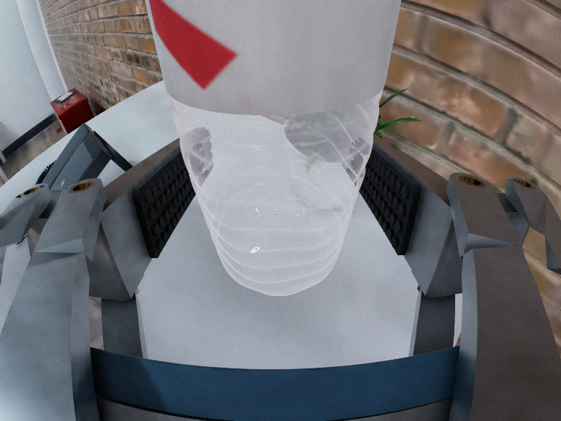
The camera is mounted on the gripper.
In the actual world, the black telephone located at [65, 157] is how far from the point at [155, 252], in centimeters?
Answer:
38.6 centimeters
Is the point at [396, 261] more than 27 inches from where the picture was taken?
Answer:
nope
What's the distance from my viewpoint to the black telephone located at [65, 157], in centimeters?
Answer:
31.3 centimeters
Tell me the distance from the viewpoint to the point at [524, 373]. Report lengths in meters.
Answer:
0.012 meters
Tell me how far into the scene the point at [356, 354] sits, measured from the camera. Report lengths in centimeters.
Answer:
23.7 centimeters
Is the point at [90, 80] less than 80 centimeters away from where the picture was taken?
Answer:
nope
